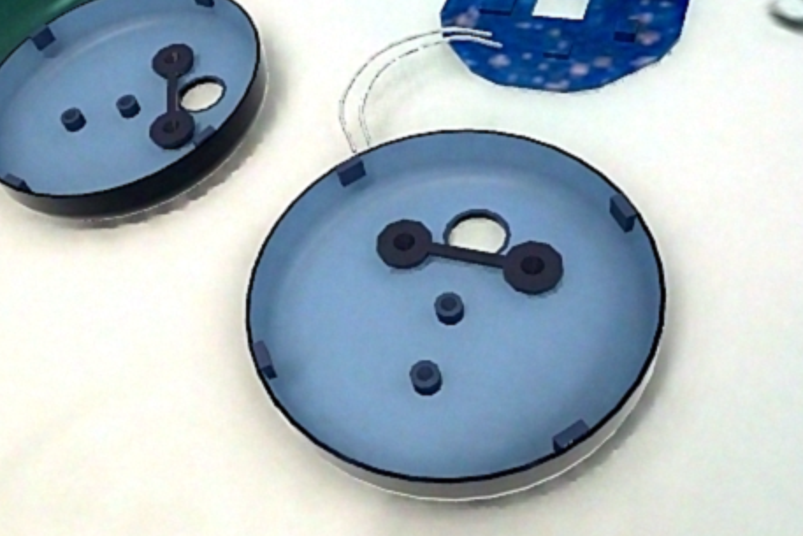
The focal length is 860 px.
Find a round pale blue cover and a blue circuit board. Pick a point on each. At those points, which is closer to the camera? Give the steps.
Round pale blue cover: pixel (352, 359), depth ≈ 14.2 cm
Blue circuit board: pixel (478, 32), depth ≈ 18.2 cm
Compare the depths: 14.2 < 18.2
Closer: round pale blue cover
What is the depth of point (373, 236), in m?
0.157
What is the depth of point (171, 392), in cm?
14.8
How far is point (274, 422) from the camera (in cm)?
14.1
